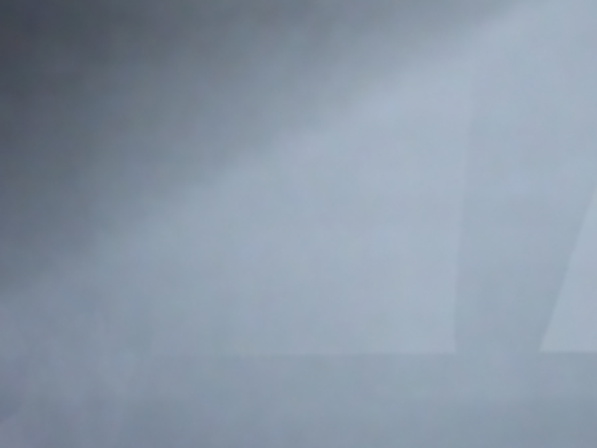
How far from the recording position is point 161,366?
0.063 m

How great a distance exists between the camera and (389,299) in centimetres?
5.5

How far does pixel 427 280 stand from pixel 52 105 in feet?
0.068

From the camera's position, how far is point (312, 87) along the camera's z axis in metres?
0.041

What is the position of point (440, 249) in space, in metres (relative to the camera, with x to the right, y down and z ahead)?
(0.007, 0.001, 0.051)

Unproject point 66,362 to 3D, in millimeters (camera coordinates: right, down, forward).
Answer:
(-13, 8, 62)

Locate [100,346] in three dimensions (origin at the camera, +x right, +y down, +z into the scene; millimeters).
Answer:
(-11, 7, 60)

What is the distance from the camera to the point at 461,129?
0.141ft

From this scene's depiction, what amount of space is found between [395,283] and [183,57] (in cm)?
1.9

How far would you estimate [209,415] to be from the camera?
2.70 inches

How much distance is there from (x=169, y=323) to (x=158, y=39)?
0.074 ft

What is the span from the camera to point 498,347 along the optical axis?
6.0cm

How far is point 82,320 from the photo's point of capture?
0.058 meters

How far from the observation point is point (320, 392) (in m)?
0.065

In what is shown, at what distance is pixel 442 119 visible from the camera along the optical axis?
4.2cm
